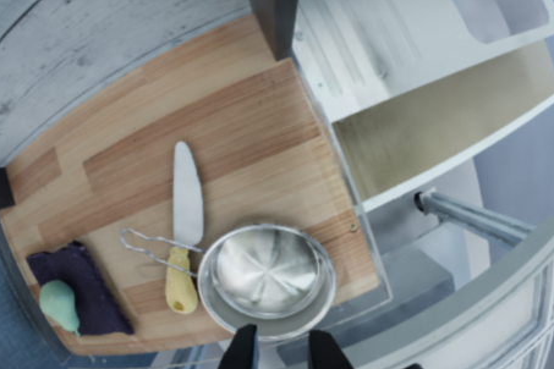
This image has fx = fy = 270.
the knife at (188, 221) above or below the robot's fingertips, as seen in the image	Above.
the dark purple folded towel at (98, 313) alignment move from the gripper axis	Left 18.2 centimetres and down 5.6 centimetres.
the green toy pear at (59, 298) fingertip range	20.7 centimetres.
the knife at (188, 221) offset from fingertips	Left 7.0 centimetres, up 5.1 centimetres and forward 6.6 centimetres.
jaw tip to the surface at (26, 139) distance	28.1 centimetres.
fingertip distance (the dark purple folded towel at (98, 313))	19.9 centimetres.
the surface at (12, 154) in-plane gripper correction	Left 28.4 centimetres and up 10.1 centimetres.
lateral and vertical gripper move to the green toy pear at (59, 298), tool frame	Left 20.3 centimetres and down 2.8 centimetres.
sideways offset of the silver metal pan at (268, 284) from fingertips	Left 1.2 centimetres.
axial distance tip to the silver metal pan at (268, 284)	7.1 centimetres.
